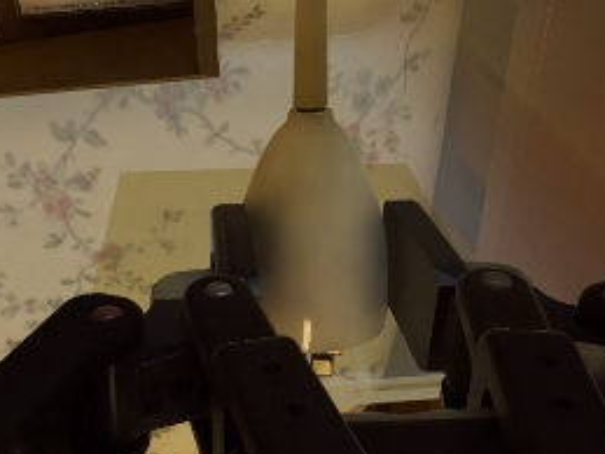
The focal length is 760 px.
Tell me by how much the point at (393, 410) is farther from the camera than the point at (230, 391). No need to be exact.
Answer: That's about 66 cm.
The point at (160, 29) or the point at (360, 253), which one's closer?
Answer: The closer one is the point at (360, 253).
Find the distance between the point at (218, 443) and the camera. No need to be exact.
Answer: Looks like 11 cm.
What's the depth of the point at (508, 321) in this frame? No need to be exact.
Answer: The point at (508, 321) sits about 12 cm away.
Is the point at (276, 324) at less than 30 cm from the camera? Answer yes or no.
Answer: Yes.
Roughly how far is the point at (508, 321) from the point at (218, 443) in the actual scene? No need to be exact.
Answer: About 5 cm, straight-line.
